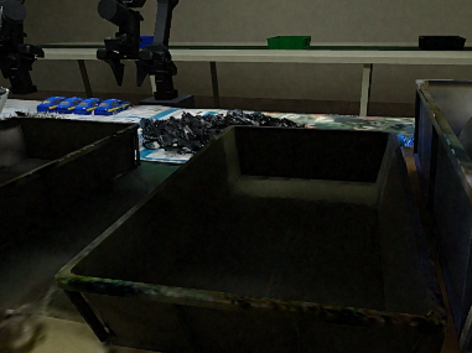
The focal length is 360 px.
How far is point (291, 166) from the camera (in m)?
0.65
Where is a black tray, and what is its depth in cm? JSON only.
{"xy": [260, 216], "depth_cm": 53.4}
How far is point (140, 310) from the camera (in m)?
0.29
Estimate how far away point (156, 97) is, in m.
1.28
